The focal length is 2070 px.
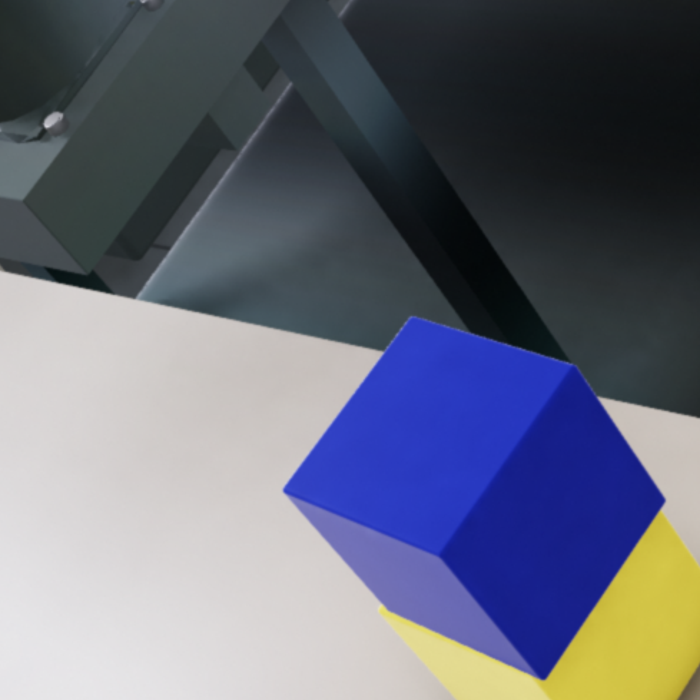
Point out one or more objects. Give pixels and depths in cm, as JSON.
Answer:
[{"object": "blue cube", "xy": [516, 548], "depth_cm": 50.9}]

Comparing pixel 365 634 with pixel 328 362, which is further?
pixel 328 362

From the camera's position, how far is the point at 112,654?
706mm

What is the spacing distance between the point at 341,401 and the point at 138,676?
0.392ft

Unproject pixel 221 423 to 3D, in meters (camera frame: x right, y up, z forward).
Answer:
(-0.047, -0.027, 0.754)

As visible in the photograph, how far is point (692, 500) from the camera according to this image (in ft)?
2.04

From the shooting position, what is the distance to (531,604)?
518 millimetres

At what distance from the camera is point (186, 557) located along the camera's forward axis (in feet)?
2.35

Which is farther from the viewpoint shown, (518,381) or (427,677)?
(427,677)

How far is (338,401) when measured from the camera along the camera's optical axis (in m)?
0.73

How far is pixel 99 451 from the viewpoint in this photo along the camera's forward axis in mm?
779

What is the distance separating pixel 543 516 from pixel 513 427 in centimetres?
2.5

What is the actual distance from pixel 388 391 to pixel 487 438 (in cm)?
3.9

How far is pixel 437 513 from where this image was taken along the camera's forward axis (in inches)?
19.69

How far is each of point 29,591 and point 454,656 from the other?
23.4cm

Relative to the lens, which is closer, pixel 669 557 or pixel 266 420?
pixel 669 557

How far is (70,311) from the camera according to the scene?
846 millimetres

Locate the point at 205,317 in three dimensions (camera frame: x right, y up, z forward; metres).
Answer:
(-0.056, 0.013, 0.799)
